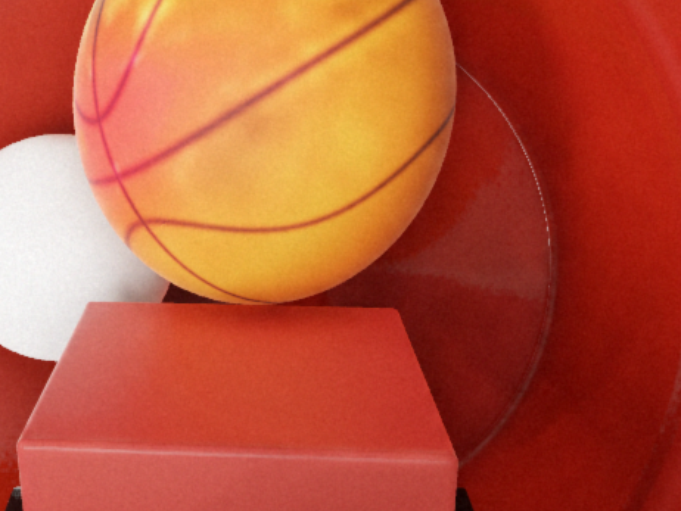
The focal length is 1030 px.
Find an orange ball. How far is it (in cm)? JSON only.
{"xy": [252, 109], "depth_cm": 12.7}
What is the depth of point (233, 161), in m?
0.129
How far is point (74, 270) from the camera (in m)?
0.163
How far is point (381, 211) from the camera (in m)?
0.139
